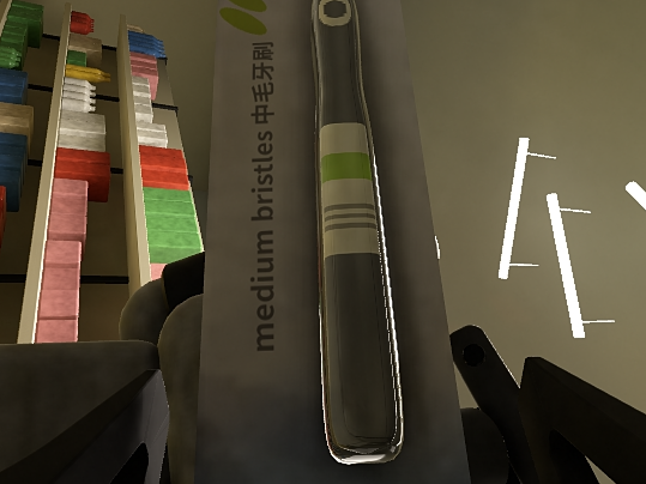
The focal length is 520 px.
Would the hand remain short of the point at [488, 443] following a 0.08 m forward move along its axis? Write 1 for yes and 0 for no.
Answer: 1
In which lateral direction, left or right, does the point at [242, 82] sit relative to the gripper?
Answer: In the photo, the point at [242, 82] is found to the left of the gripper.
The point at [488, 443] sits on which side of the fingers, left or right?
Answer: From the hand's current position, the point at [488, 443] is to the right.
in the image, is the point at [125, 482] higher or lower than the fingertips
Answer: The point at [125, 482] is lower in the image.
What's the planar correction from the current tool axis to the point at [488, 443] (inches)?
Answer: The in-plane displacement from the gripper axis to the point at [488, 443] amounts to 4.4 in right and 7.8 in down.
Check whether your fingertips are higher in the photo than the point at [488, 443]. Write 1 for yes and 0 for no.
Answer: 1.
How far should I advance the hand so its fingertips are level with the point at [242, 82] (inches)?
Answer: The forward offset of the point at [242, 82] from the gripper's fingertips along the tool axis is 2.4 in.
